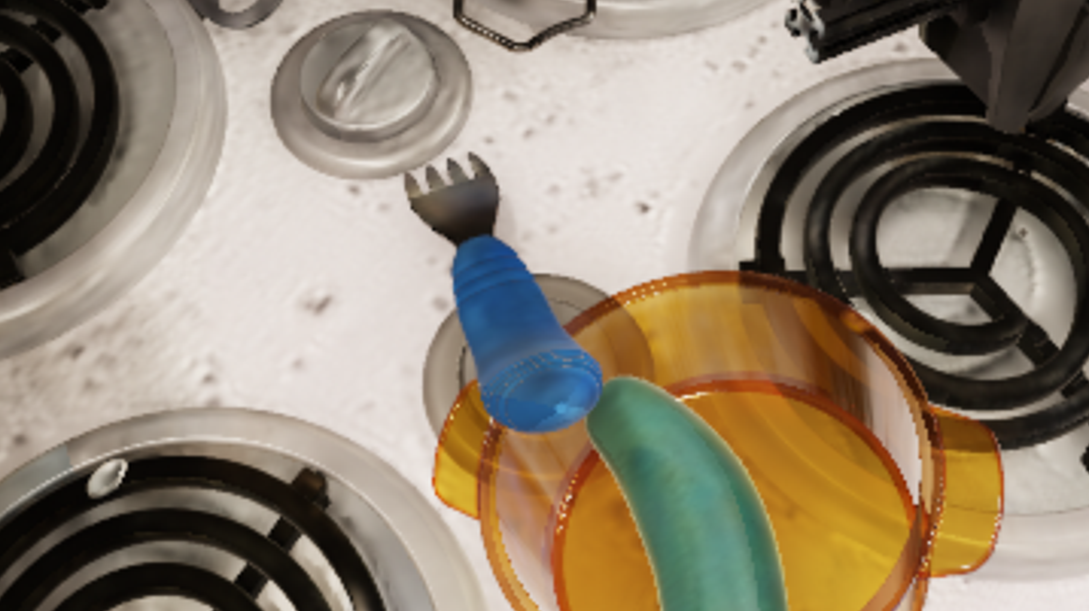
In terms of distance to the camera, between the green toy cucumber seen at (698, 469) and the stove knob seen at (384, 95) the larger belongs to the stove knob.
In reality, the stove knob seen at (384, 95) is 0.04 m wide.
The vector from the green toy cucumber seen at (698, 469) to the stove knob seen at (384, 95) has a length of 0.14 m.
